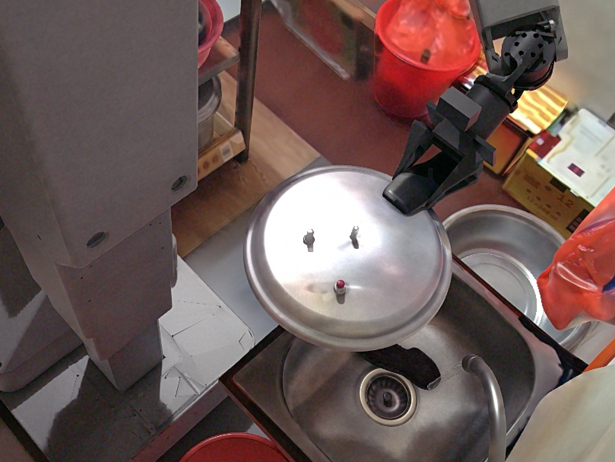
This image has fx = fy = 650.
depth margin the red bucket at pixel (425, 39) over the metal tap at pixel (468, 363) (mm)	1293
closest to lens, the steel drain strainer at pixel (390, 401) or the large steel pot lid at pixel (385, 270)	large steel pot lid
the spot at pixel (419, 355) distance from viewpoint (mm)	1145
